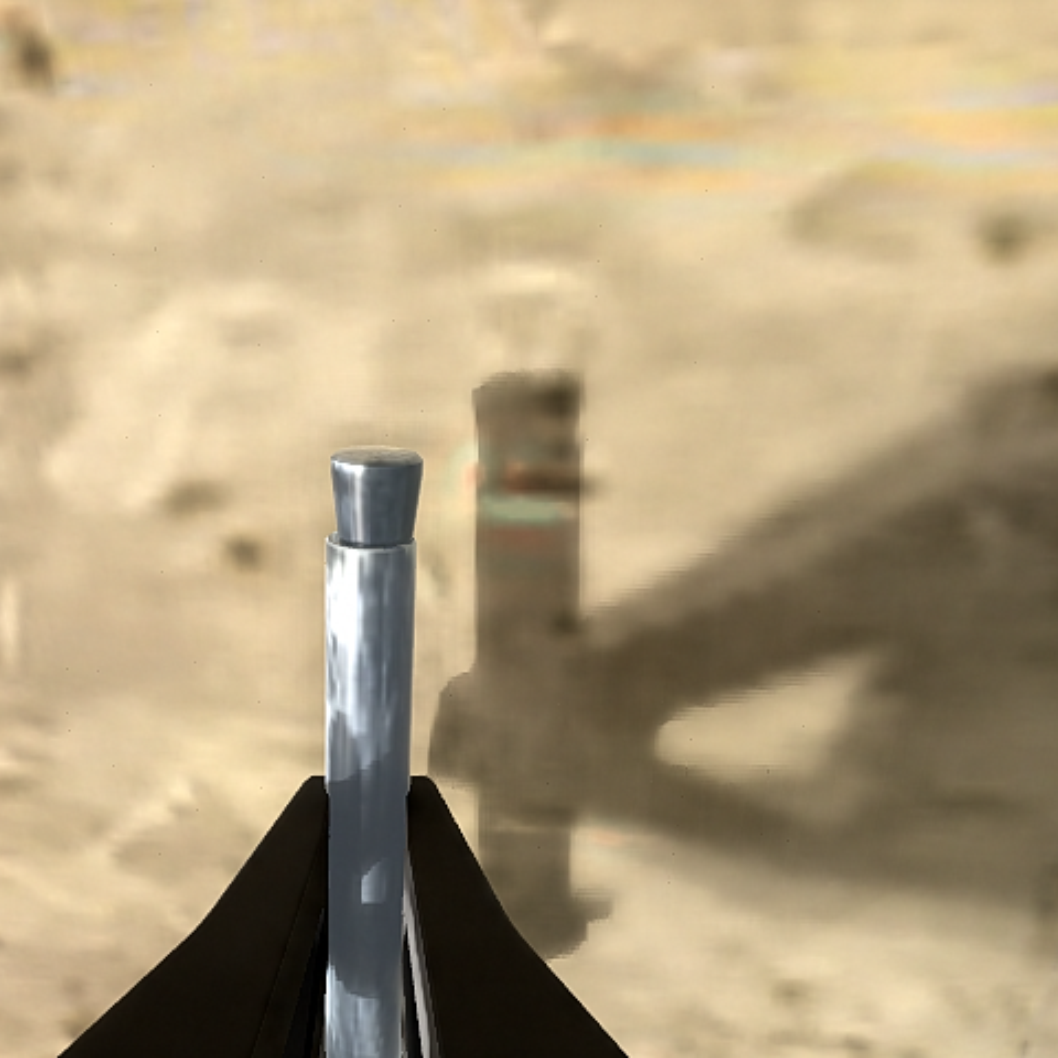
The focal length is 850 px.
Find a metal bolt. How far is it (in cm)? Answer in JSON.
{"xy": [358, 472], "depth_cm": 8.4}
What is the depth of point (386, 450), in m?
0.090
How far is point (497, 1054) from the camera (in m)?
0.054
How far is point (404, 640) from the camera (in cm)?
9.0
